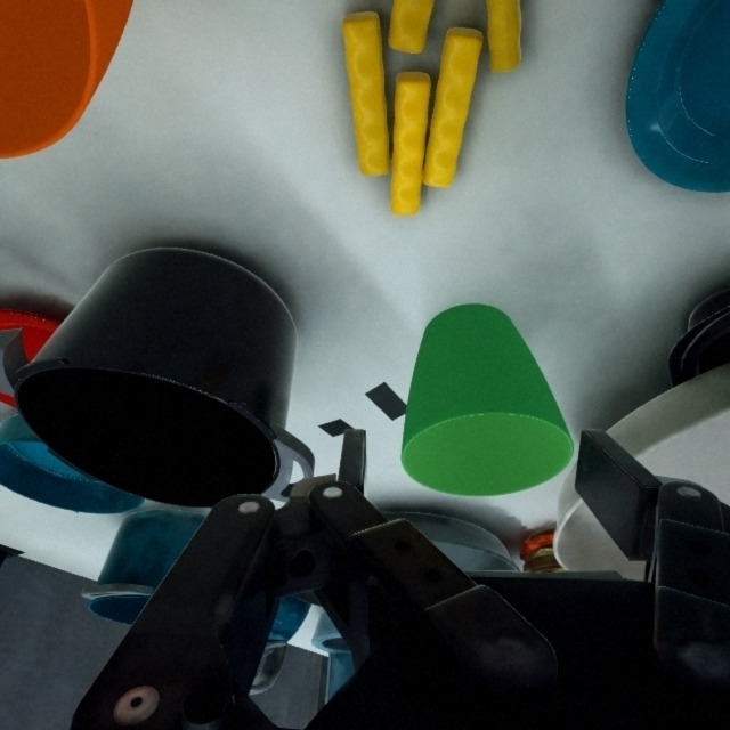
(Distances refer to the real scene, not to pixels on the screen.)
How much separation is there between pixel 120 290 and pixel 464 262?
0.156m

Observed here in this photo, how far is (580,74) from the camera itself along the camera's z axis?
0.592ft

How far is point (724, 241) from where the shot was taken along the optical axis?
23.3 centimetres

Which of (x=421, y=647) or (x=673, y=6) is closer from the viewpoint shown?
(x=421, y=647)

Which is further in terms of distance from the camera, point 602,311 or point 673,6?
point 602,311

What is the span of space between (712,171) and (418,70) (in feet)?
0.394

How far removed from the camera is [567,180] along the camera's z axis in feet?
0.696

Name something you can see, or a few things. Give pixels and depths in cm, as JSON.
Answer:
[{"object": "black container", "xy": [186, 394], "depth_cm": 30.6}, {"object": "yellow toy chip", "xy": [454, 104], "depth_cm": 17.9}, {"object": "green cup", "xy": [510, 435], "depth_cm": 27.2}]

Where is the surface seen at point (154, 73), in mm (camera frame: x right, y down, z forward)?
(-76, -106, 184)

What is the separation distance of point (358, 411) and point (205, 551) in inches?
9.91

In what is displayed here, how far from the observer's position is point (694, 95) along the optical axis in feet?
0.595

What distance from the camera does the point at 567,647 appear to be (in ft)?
0.251

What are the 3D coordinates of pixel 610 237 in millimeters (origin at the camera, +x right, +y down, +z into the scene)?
(113, -58, 233)

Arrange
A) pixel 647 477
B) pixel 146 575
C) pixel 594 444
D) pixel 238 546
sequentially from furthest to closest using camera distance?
pixel 146 575 > pixel 594 444 > pixel 647 477 > pixel 238 546

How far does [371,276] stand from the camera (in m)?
0.255

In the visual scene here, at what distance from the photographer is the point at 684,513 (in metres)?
0.108

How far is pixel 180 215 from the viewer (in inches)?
9.05

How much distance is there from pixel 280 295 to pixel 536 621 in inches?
8.39
